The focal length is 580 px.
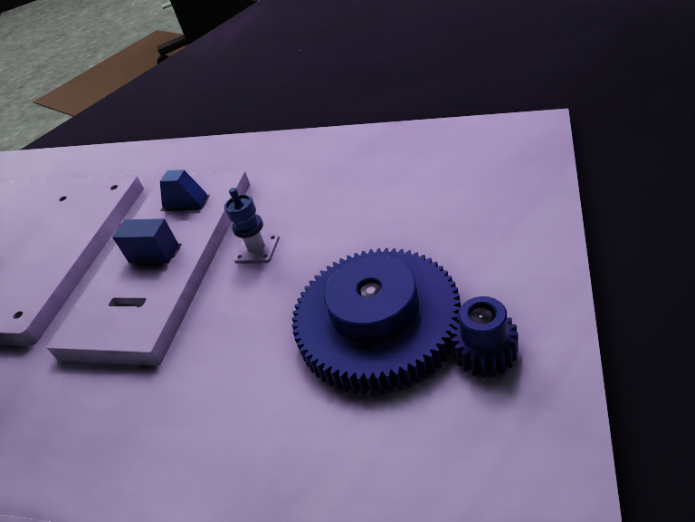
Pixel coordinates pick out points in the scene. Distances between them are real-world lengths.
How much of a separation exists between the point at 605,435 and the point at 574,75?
228 mm

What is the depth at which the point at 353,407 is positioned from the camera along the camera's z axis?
195mm

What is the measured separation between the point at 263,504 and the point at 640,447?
0.377 feet

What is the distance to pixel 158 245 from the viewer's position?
24.9cm

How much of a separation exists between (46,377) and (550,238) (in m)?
0.212

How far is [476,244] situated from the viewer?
9.38 inches

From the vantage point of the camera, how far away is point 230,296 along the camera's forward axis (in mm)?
246

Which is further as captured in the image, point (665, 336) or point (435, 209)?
point (435, 209)

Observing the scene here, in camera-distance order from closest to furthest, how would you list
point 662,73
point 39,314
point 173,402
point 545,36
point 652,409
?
point 652,409 → point 173,402 → point 39,314 → point 662,73 → point 545,36

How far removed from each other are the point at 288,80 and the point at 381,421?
281 mm

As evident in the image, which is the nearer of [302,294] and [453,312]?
[453,312]

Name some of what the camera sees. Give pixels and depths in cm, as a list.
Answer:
- blue round stepped knob (251, 221): 24.8 cm
- small blue toothed cylinder (469, 351): 18.9 cm
- blue angular peg (174, 182): 27.4 cm

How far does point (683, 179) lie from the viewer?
0.250 m

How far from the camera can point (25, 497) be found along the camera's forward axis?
7.71 inches

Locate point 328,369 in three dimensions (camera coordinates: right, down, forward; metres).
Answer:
(-0.006, 0.037, 0.197)

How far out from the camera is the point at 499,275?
22.4cm

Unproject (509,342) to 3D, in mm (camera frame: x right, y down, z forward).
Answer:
(53, 26, 189)

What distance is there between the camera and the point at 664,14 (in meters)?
0.357
